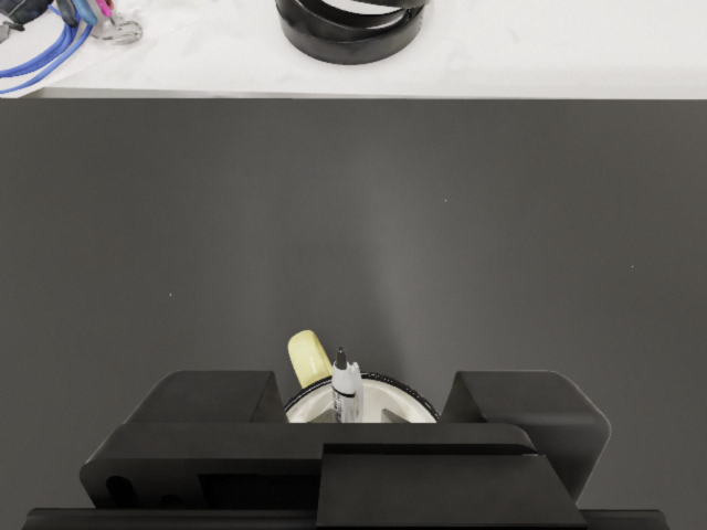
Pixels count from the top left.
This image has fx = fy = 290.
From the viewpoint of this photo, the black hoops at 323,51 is 13.8 inches away.
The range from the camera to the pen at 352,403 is 5.2 inches.
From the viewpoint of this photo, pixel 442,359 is 8.9 inches away.
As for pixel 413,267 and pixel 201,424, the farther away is pixel 413,267.
